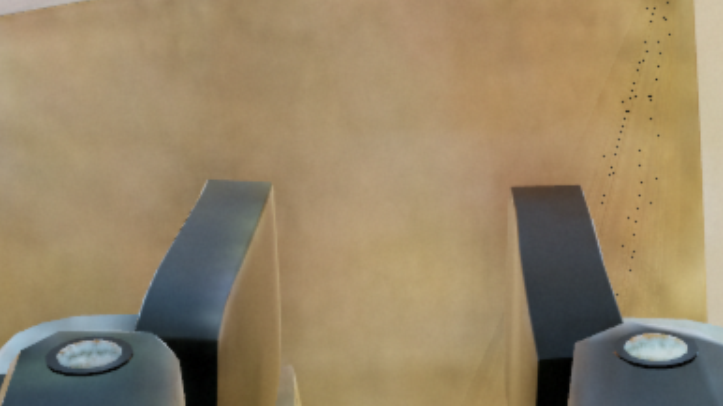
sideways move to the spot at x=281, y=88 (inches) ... 0.5 to the left
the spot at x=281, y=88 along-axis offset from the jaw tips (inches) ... 1.0
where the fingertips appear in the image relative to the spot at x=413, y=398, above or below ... above
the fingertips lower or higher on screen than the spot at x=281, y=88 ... lower
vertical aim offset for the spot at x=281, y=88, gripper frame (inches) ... 0.5 up
